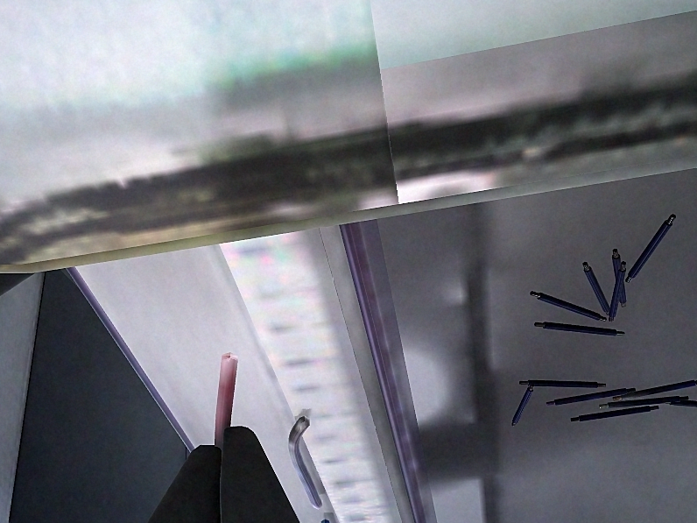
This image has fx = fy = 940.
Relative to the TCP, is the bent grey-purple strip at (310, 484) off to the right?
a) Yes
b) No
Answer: a
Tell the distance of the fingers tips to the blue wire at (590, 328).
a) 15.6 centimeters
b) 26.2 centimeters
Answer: a
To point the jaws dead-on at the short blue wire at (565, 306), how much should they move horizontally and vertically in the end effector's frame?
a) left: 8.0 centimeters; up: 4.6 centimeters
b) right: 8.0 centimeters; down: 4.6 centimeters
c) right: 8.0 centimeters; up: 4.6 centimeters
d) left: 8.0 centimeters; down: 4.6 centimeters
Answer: b
